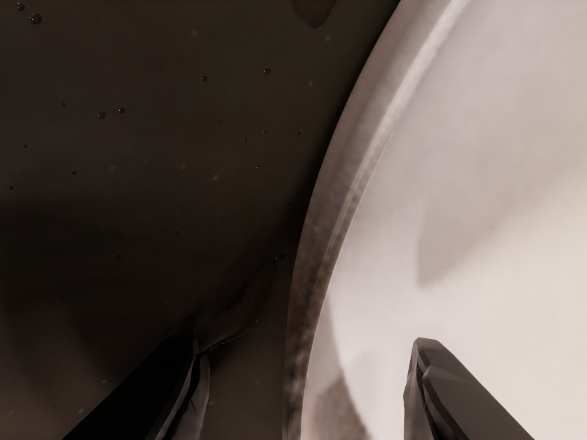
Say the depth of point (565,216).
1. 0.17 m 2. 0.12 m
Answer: 2
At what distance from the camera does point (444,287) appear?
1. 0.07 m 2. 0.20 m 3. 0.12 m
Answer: 3
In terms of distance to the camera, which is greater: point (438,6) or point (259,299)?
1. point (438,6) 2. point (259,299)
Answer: 2
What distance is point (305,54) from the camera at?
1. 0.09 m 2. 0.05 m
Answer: 1
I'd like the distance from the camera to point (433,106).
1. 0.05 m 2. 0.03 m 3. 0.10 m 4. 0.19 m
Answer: 3
